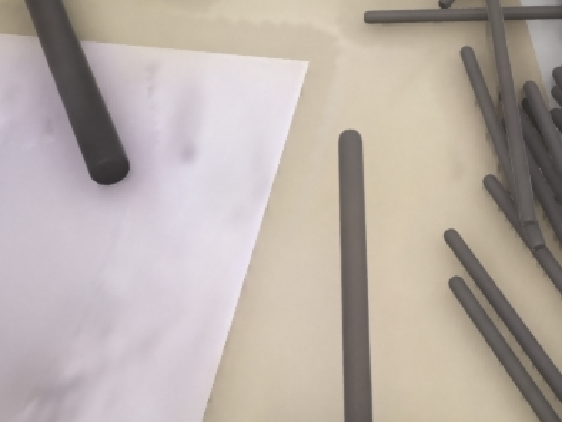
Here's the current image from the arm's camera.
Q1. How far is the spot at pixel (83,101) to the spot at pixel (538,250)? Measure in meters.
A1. around 0.128 meters

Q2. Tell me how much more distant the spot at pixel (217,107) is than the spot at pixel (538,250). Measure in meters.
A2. around 0.047 meters

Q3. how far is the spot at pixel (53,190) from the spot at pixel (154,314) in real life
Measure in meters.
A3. around 0.052 meters

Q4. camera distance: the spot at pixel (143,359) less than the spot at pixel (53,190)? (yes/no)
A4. yes

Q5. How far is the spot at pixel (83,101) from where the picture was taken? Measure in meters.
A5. around 0.259 meters

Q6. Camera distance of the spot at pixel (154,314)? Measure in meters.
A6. around 0.231 meters

